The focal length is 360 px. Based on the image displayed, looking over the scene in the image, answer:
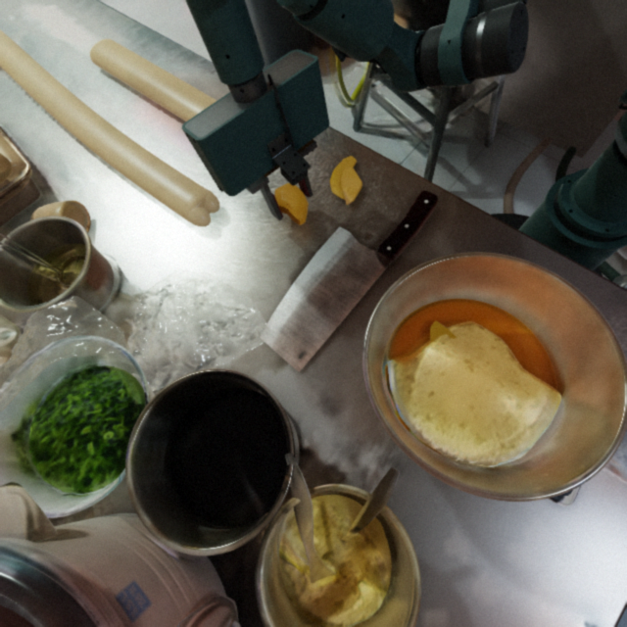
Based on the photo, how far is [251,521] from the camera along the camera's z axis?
0.36 m

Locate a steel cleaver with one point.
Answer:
[331, 300]

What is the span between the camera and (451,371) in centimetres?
35.8

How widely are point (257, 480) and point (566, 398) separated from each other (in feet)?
1.06

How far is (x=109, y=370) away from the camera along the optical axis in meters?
0.41

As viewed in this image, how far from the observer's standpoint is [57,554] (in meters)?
0.23

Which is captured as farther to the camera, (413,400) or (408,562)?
(413,400)

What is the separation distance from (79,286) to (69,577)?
0.33 meters

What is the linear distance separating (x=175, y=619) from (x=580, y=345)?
16.21 inches

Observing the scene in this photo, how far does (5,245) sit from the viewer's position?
1.496 ft

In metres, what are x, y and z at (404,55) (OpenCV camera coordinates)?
(0.103, -0.293, 0.409)

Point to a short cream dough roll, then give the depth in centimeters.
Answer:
(187,108), 57.6 centimeters

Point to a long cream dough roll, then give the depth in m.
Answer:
(175,182), 0.518 m

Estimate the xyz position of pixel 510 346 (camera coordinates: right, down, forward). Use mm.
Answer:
(213, 35, 388)

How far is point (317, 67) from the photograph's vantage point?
1.219 feet

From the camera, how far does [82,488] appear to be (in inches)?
14.44

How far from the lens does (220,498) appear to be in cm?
36.8

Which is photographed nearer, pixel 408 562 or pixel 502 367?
pixel 408 562

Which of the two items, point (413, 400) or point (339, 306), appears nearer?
point (413, 400)

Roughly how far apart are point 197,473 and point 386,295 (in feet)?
0.89

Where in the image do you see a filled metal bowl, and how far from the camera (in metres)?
(525, 413), 0.341 metres
